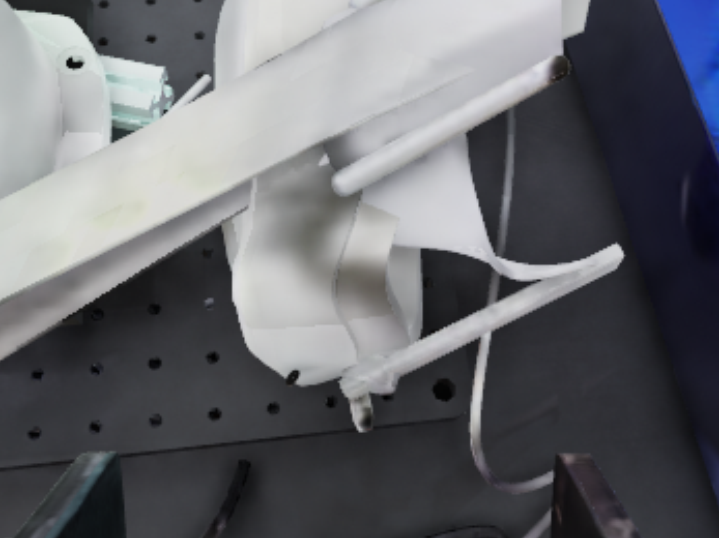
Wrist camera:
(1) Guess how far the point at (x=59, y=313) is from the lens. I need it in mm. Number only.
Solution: 247
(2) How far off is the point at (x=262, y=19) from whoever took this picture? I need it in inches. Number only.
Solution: 10.5
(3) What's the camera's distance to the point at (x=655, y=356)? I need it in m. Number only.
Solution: 0.348
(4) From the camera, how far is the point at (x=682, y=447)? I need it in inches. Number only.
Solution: 13.1
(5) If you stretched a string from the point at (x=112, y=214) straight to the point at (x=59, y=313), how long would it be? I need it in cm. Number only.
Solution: 4.2
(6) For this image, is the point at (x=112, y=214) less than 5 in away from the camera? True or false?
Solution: false
